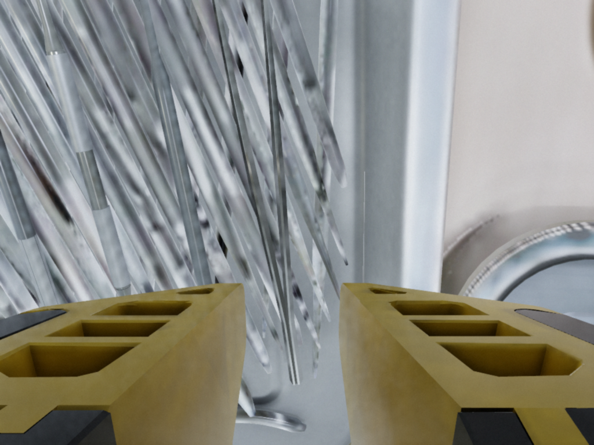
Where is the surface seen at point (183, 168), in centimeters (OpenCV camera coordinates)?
(-3.4, -1.6, 14.4)

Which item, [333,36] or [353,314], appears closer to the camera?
[353,314]

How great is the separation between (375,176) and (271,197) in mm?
34

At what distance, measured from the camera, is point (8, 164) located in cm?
14.5

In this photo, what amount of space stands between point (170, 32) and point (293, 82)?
39mm

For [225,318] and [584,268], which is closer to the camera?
[225,318]

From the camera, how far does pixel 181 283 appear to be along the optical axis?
164mm

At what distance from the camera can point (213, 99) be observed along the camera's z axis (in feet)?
0.47

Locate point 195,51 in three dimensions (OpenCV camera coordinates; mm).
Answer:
(-28, -48, 137)

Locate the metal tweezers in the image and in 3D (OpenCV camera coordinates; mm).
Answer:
[277, 154], at (-6, -20, 143)

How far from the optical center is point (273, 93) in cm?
13.7

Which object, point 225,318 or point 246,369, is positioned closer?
point 225,318

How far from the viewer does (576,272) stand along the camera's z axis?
0.568ft

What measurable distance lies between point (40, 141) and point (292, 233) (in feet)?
0.27

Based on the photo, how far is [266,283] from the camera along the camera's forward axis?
165 millimetres

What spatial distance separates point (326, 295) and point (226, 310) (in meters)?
0.10

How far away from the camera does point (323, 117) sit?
14.3cm

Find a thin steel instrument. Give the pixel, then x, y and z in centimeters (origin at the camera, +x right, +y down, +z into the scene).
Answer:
[286, 95], at (-0.3, -3.7, 14.1)

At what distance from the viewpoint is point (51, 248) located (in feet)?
0.52
